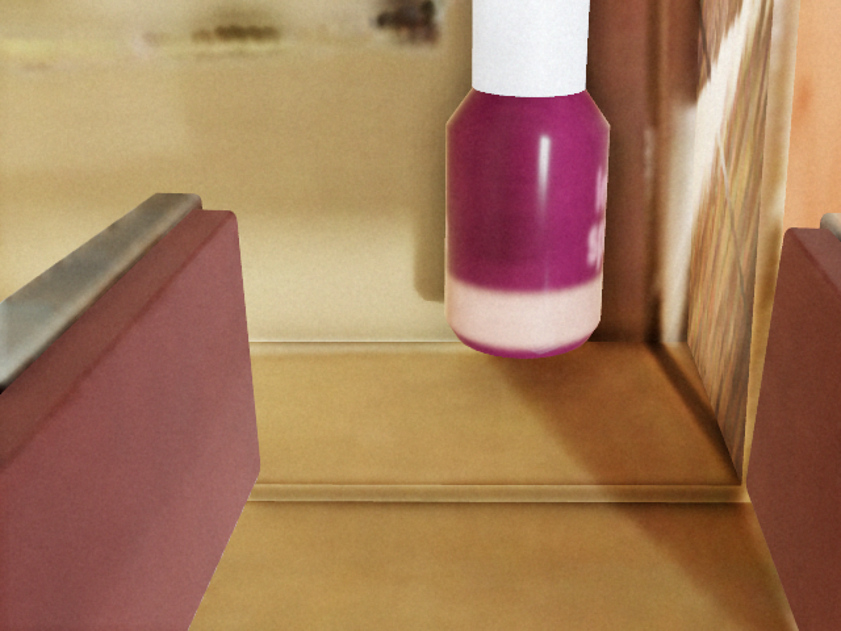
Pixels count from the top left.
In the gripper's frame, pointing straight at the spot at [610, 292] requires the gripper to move down.
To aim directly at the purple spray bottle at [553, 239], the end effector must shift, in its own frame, down.
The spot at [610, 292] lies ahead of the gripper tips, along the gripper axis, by 4.9 inches.
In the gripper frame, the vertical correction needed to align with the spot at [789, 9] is 0.7 inches up.
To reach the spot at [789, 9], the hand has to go right.
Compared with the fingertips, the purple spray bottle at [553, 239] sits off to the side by 0.3 inches right.
